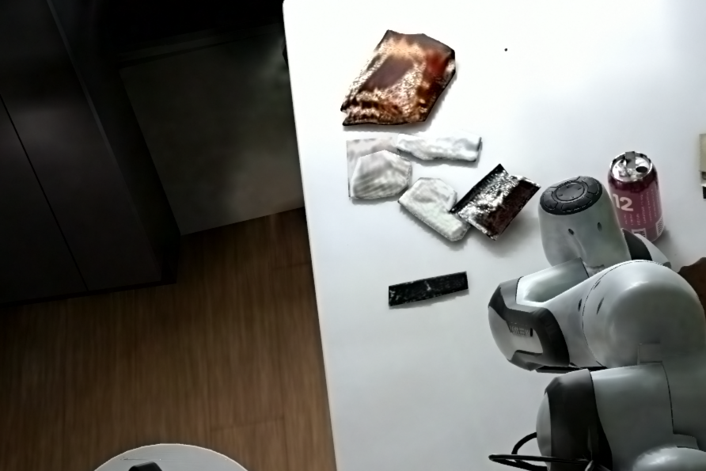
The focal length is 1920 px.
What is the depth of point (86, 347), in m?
3.66
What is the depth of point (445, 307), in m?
2.56
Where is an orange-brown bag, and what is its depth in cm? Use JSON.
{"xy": [409, 96], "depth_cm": 283.4}
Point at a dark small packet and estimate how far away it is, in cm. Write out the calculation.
Pixel: (495, 202)
Opposite edges: (473, 224), (514, 175)
Apparent span = sqrt((514 - 473)**2 + (224 - 175)**2) = 64 px
Actual span ~ 9.2 cm
Distance = focal length * actual span / apparent span = 1920 * 9.2 / 64 = 276.0 cm
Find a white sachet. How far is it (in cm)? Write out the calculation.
Pixel: (458, 144)
Opposite edges: (396, 142), (479, 146)
Apparent span = sqrt((479 - 396)**2 + (146 - 142)**2) = 83 px
Actual span ~ 12.5 cm
Distance = focal length * actual span / apparent span = 1920 * 12.5 / 83 = 289.2 cm
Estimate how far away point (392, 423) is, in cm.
244.0
